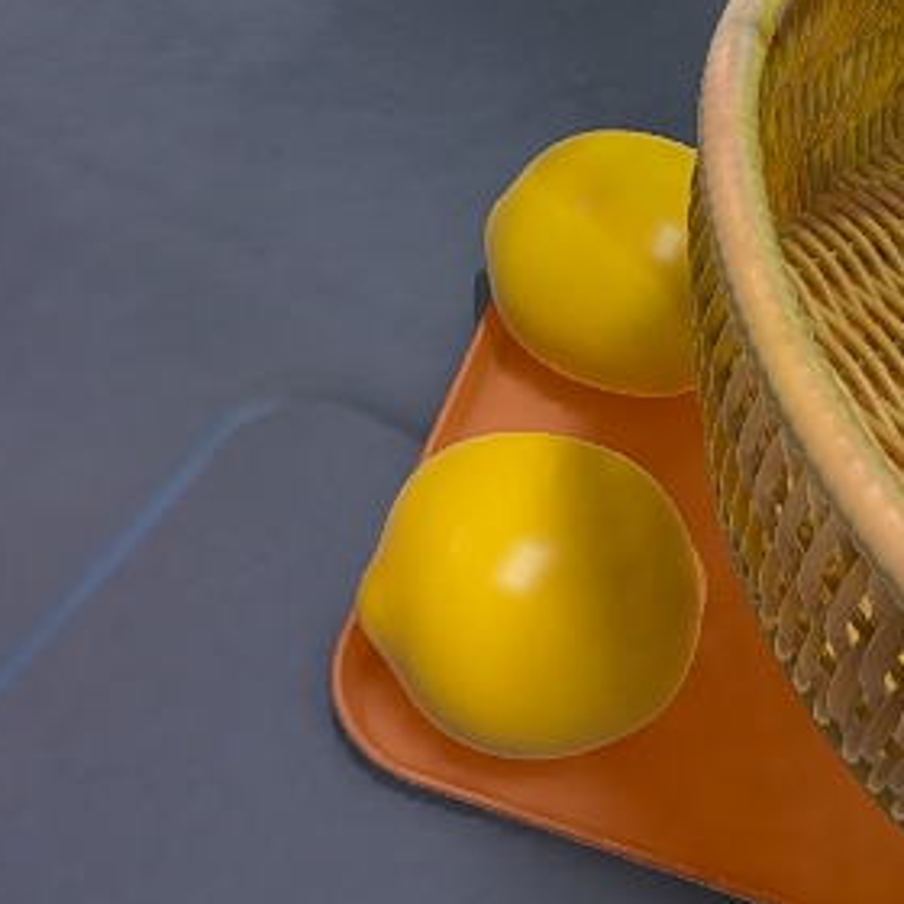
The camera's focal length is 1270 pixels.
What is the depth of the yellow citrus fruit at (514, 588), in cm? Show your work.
True span ≈ 7.7 cm
Opposite edges: (381, 535), (693, 660)
Span in the image = √((693 - 381)² + (660 - 535)²) = 336 px
Depth = focal length × true span / span in the image = 1270 × 7.7 / 336 = 29.1 cm
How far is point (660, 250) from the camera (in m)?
0.341
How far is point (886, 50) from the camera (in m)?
0.262
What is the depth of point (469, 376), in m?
0.386
